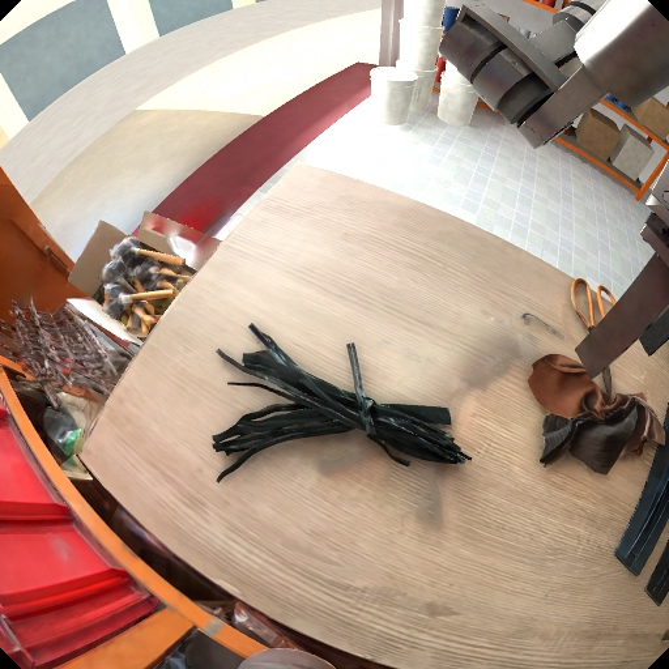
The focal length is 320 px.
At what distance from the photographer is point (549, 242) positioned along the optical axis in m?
1.383

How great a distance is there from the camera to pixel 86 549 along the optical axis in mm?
223

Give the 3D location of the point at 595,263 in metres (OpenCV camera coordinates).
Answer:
(1.482, -0.405, 1.332)

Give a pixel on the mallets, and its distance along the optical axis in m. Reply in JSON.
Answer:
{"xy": [130, 252], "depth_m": 0.827}

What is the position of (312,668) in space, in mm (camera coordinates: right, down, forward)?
(-20, 309, 174)

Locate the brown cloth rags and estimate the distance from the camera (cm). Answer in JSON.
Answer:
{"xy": [563, 374], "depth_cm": 33.6}

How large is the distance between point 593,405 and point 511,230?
139.6 centimetres

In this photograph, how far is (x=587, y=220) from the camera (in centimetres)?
147.4

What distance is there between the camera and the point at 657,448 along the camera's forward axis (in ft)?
0.916

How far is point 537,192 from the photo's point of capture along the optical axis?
61.11 inches

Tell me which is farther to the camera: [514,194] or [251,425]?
[514,194]

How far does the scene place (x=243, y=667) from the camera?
0.171 metres

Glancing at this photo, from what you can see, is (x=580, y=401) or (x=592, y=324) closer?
(x=580, y=401)

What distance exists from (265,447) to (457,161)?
6.483 ft

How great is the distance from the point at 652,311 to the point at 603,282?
1.788m

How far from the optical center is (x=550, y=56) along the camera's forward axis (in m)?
0.164

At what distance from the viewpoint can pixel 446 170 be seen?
1.603 m

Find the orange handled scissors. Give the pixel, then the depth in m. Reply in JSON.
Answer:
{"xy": [578, 281], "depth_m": 0.391}

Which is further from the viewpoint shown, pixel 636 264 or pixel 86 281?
pixel 636 264

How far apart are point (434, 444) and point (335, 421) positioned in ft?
0.339
